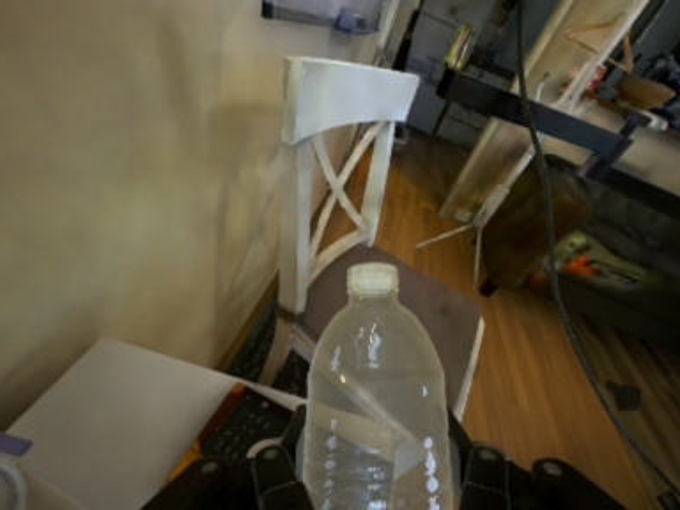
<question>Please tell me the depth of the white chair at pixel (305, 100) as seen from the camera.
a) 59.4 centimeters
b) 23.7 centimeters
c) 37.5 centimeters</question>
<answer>c) 37.5 centimeters</answer>
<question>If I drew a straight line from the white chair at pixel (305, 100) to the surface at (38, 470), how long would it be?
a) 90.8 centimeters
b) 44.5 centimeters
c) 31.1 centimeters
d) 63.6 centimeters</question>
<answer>b) 44.5 centimeters</answer>
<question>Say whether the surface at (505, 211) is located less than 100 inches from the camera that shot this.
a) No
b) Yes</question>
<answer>b) Yes</answer>
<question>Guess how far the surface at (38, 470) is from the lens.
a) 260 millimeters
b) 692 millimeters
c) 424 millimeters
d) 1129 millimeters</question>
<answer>a) 260 millimeters</answer>
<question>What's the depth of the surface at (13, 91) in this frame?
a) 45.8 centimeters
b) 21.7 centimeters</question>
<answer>b) 21.7 centimeters</answer>
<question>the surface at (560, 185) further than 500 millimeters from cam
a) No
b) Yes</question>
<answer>b) Yes</answer>
